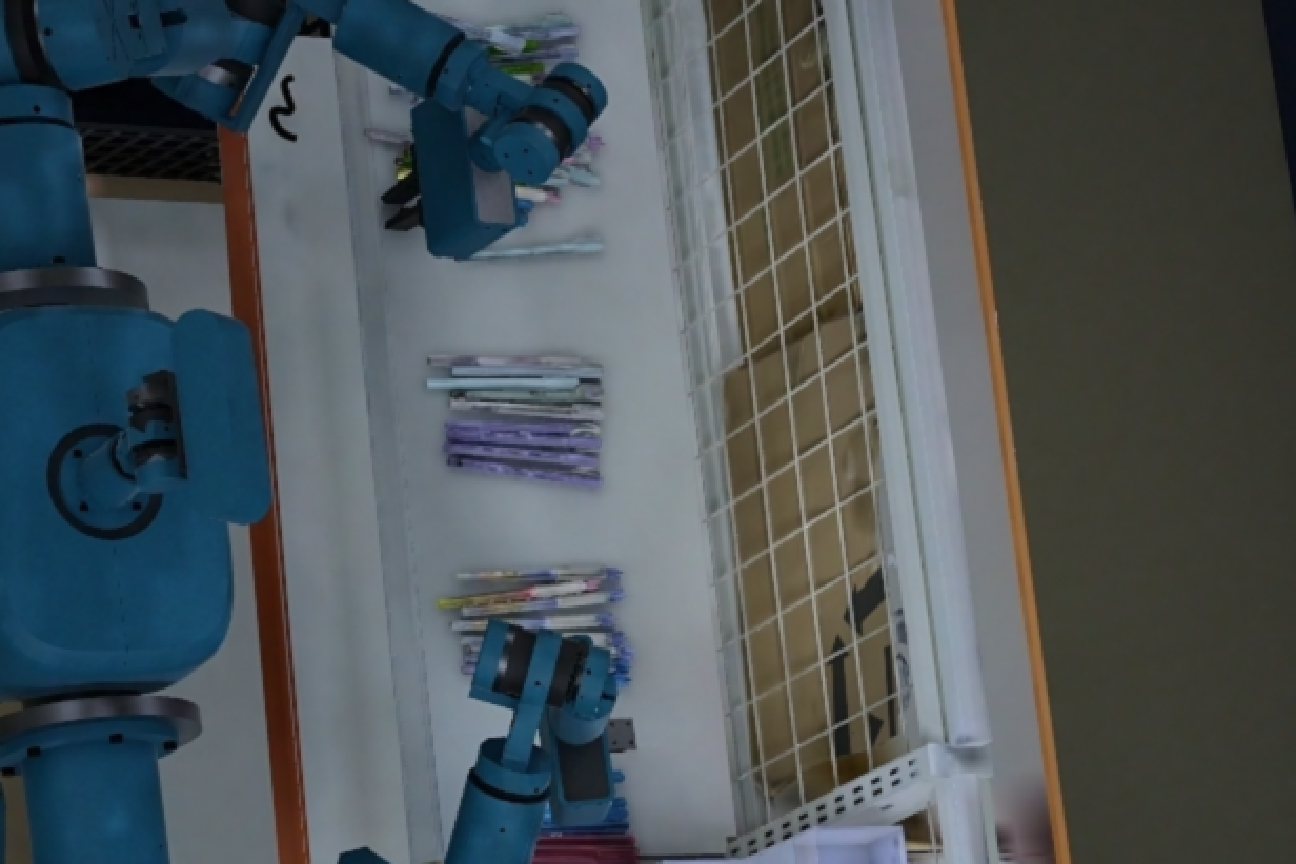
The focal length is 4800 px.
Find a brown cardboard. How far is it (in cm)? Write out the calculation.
Pixel: (869, 604)
Opposite edges: (864, 568), (872, 632)
Span in the image = √((872 - 864)² + (632 - 568)²) = 64 px
Real span ≈ 5.8 cm
Distance = focal length × real span / span in the image = 4800 × 5.8 / 64 = 435.0 cm
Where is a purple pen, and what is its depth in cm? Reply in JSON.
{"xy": [453, 425], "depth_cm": 430.2}
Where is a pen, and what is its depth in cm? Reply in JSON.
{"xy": [577, 600], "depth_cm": 430.6}
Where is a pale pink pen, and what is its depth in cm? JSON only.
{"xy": [518, 360], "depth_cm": 435.1}
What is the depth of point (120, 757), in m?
3.592
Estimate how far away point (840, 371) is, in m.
4.211
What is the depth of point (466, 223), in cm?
419.5
